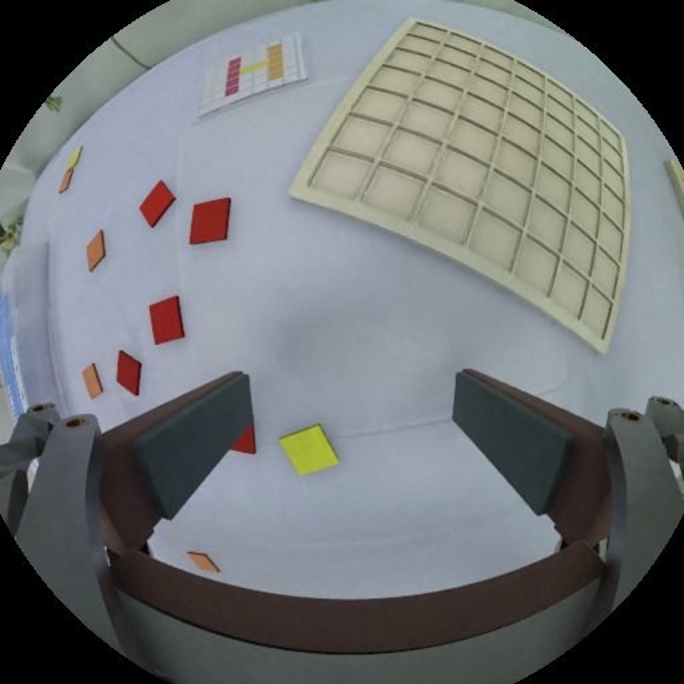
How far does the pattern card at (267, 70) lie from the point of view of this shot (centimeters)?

11.2 centimeters.

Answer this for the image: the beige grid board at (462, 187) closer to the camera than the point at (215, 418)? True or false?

false

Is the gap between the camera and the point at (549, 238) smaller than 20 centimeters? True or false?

true

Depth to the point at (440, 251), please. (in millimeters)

That's 116 millimeters.

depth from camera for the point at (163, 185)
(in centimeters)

12.8 centimeters or so.

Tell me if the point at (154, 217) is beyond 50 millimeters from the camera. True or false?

true

